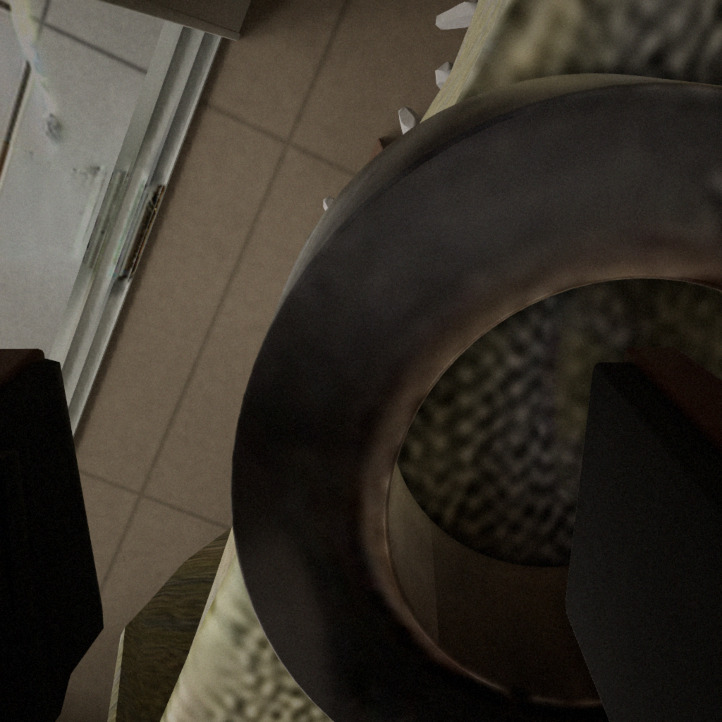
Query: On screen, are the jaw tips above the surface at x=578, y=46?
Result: no
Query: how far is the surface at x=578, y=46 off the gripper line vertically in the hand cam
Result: up: 3.7 centimeters
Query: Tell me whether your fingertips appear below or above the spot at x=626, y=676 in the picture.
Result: above
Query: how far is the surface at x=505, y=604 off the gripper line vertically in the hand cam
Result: down: 2.1 centimeters
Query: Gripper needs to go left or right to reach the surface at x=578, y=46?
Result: right
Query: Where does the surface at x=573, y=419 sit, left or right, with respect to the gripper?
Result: right
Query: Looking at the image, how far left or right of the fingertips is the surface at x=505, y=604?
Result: right: 1.9 centimeters
